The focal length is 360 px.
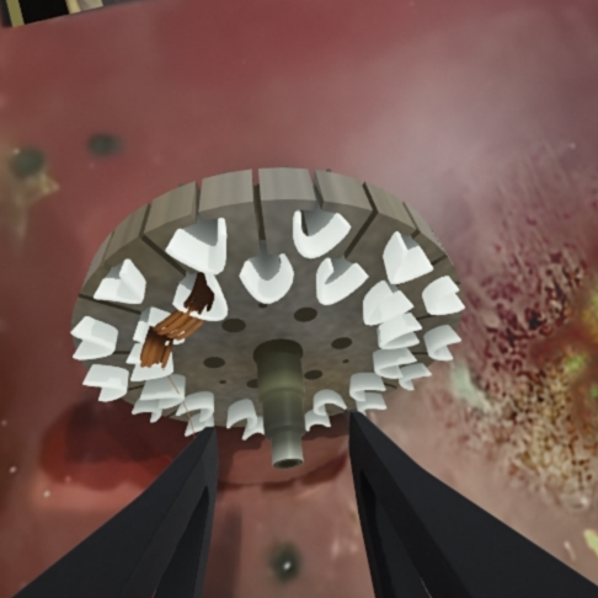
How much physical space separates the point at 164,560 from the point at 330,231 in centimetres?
7.4

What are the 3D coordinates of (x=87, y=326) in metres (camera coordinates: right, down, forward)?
(-0.063, 0.008, 0.109)

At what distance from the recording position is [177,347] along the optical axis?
0.425ft

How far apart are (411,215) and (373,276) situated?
2.1 centimetres

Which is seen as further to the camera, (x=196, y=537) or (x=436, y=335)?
(x=436, y=335)

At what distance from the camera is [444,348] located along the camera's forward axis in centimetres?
14.5

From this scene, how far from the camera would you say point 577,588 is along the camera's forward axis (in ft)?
0.15

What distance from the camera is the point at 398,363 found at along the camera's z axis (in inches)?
5.56

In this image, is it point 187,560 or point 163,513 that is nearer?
point 163,513

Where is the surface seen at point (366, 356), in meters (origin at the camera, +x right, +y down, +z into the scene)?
(0.027, 0.023, 0.150)

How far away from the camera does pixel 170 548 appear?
69mm

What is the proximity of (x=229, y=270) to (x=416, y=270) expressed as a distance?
0.172ft

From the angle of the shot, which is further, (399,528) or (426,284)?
(426,284)

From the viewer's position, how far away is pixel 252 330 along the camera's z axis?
0.13 m

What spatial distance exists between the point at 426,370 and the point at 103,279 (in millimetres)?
127

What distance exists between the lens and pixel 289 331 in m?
0.13

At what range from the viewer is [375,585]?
0.09 metres
